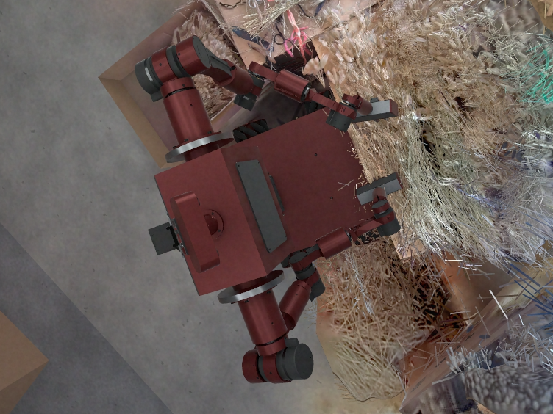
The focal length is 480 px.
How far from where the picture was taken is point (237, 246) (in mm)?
1075

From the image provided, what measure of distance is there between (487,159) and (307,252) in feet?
2.198

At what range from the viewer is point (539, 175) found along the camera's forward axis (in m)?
1.469

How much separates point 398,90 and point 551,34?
476 millimetres

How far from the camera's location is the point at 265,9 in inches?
68.66

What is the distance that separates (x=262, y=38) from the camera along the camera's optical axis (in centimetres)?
180.2

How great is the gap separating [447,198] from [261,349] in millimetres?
898

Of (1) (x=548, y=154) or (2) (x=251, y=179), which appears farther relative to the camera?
(1) (x=548, y=154)

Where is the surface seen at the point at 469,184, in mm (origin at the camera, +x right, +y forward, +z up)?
(658, 1615, 76)

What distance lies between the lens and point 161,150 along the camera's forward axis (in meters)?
2.156

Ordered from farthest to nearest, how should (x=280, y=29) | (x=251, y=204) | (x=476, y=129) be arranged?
(x=280, y=29)
(x=476, y=129)
(x=251, y=204)

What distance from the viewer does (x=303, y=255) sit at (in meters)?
1.505

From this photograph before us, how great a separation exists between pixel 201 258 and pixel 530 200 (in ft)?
3.703

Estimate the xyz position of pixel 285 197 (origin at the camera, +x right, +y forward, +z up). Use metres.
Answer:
(0.040, 2.076, 0.040)

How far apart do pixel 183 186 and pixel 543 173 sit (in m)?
1.107

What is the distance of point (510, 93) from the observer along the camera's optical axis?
56.71 inches

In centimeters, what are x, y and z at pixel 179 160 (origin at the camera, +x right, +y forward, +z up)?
(-24.6, 121.1, 11.9)

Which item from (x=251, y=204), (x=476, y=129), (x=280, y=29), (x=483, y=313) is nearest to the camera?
(x=251, y=204)

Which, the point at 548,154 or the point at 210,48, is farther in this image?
the point at 210,48

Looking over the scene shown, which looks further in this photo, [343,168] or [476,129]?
[343,168]

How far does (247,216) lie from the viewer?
1073 mm

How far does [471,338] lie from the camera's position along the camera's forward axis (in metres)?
2.003

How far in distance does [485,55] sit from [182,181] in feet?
3.186
